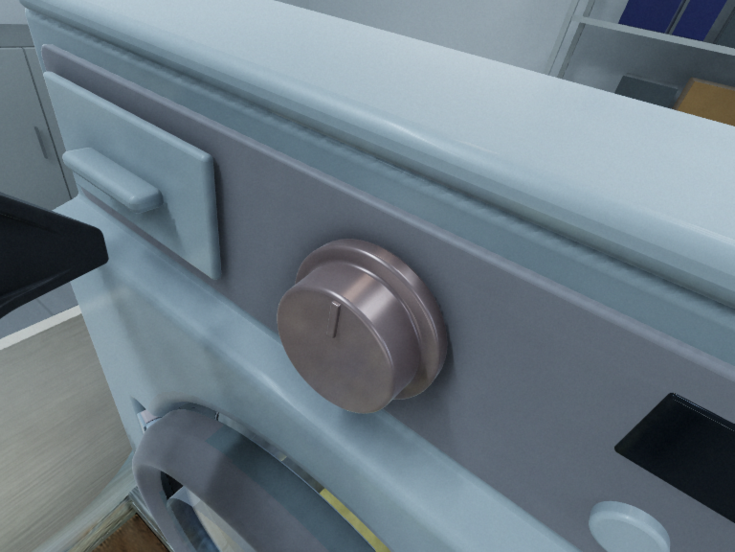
Which sits in front relative to the camera, point (392, 408) or the washing machine dial at (396, 333)? Use a full sentence.
Between point (392, 408) and the washing machine dial at (396, 333), the one more in the foreground is the washing machine dial at (396, 333).

Could you work out the distance between point (198, 312) and the washing machine dial at (396, 333)? Use a full sentence.
Taking depth into account, point (198, 312) and the washing machine dial at (396, 333) are 104mm apart.

How far is point (167, 466) away from the washing machine soap drawer at (100, 161)? Use a full sentence.
As the crow flies, point (167, 466) to the washing machine soap drawer at (100, 161) is 134mm.

What's the additional depth of point (472, 490) compared with point (533, 305)? Use a full sentence.
Relative to the camera, point (472, 490) is deeper than point (533, 305) by 38mm.

What's the spatial distance between point (172, 440) and point (298, 16)? Tell me briefly.
Point (172, 440) and point (298, 16) are 218mm apart.

